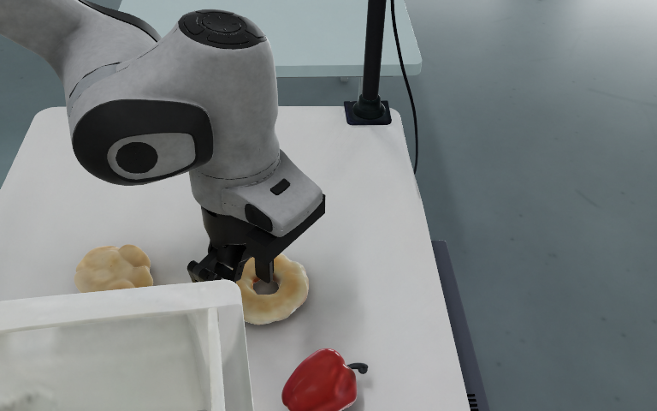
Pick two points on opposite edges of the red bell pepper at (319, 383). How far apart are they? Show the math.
Real size ≈ 6.9 cm
Opposite edges: (293, 372), (355, 399)
Apparent size = √((355 − 293)² + (399 − 372)²) = 68 px
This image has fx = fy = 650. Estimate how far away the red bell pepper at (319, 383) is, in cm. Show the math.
Distance = focal length × real size / apparent size = 650 × 6.9 / 68 = 66.0 cm
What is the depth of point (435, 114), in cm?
240.1
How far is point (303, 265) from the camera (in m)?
0.842
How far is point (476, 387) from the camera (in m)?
1.090
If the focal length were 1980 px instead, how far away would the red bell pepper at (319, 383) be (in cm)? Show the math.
Distance = focal length × real size / apparent size = 1980 × 6.9 / 68 = 200.9 cm
